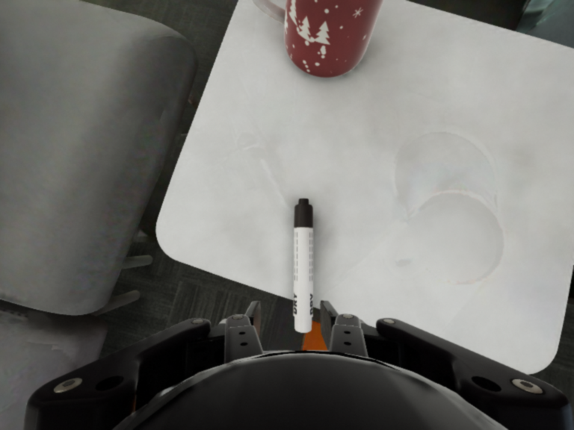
**Tell me if the spot at pixel (134, 288) is beyond 600 mm from the camera.
Options: Yes | No**
Yes

**Need to know the nearer one: the spot at pixel (90, 178) or the spot at pixel (286, 36).
Options: the spot at pixel (286, 36) | the spot at pixel (90, 178)**
the spot at pixel (286, 36)

**How far off is the spot at pixel (45, 257) from whoever took this picture?
Options: 401 mm | 244 mm | 657 mm**
401 mm

**distance the spot at pixel (90, 178) and the spot at pixel (554, 33)
Options: 1651 mm | 6212 mm | 3203 mm**
1651 mm

